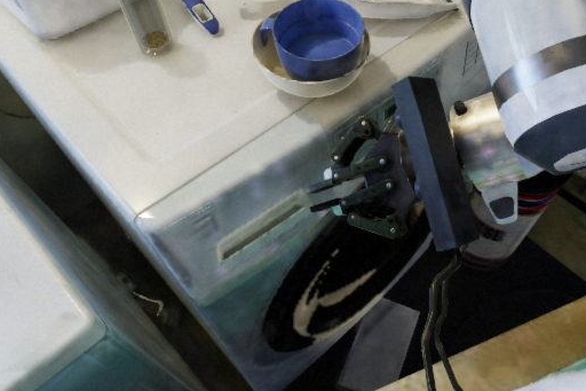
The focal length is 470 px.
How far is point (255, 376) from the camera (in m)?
0.98
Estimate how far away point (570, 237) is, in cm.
168.3
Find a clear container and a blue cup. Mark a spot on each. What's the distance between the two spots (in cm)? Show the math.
Clear container: at (150, 23), depth ~ 56.6 cm
Blue cup: at (335, 44), depth ~ 59.7 cm
Offset across the image ~ 22.2 cm
Depth offset = 59.7 - 56.6 = 3.1 cm
Distance = sqrt(offset across the image**2 + depth offset**2) = sqrt(22.2**2 + 3.1**2) = 22.4 cm
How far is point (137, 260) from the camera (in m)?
1.54
